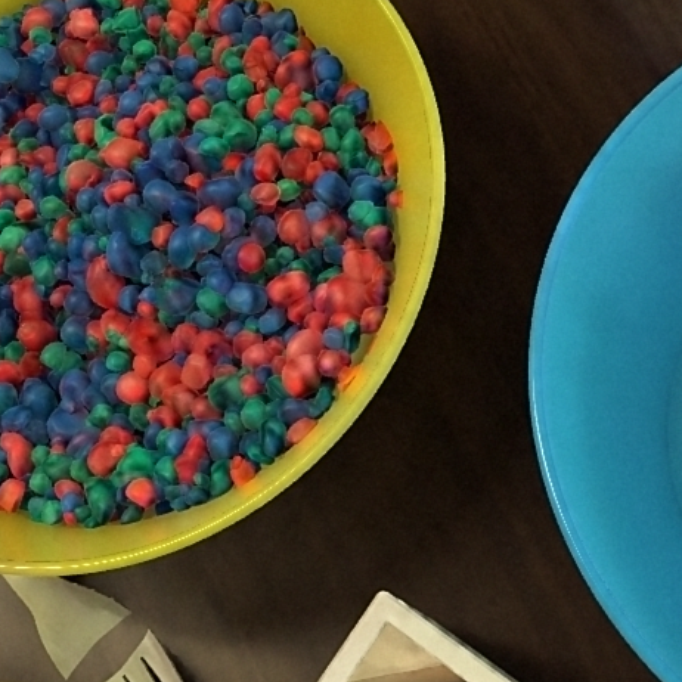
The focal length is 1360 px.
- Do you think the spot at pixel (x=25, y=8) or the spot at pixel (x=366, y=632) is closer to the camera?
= spot at pixel (x=366, y=632)
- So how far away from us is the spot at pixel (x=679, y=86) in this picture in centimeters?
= 29.7
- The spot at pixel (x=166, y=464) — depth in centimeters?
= 32.5
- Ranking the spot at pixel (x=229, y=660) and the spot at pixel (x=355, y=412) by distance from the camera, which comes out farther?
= spot at pixel (x=229, y=660)
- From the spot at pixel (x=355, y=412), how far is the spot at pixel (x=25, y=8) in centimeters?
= 15.7
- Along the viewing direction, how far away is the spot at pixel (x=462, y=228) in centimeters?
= 36.9
